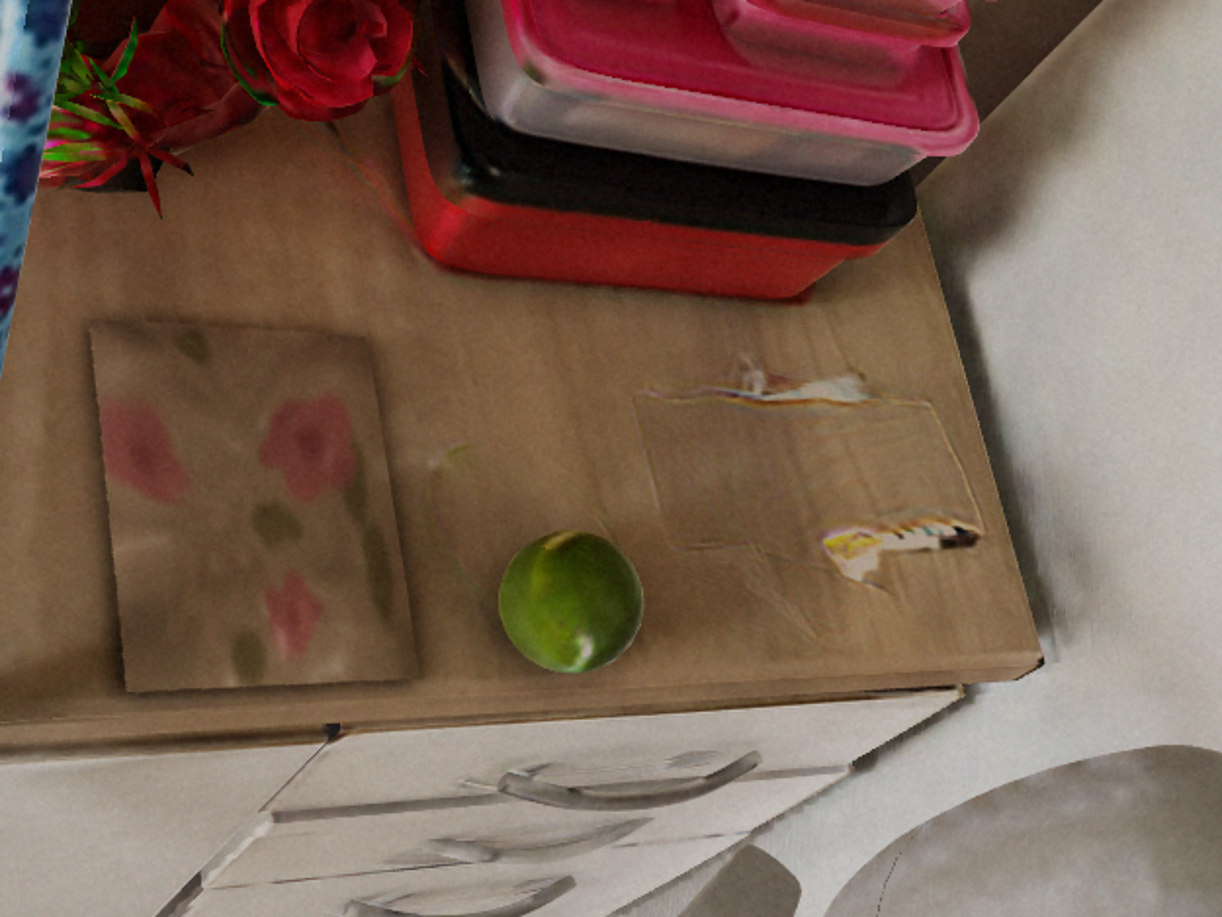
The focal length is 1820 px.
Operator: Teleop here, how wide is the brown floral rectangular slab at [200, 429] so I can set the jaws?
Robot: 129 millimeters.
